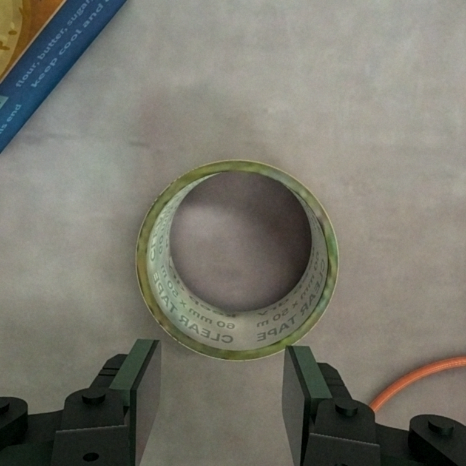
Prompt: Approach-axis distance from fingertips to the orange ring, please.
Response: approximately 116 millimetres

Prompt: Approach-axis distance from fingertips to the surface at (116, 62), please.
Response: approximately 129 millimetres

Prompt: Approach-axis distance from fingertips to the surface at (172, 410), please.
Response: approximately 125 millimetres

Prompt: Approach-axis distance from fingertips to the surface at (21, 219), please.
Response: approximately 130 millimetres

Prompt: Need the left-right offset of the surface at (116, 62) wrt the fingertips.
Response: left: 56 millimetres

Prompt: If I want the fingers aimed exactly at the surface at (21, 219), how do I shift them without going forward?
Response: left: 110 millimetres; up: 32 millimetres

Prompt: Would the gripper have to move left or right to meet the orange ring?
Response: right

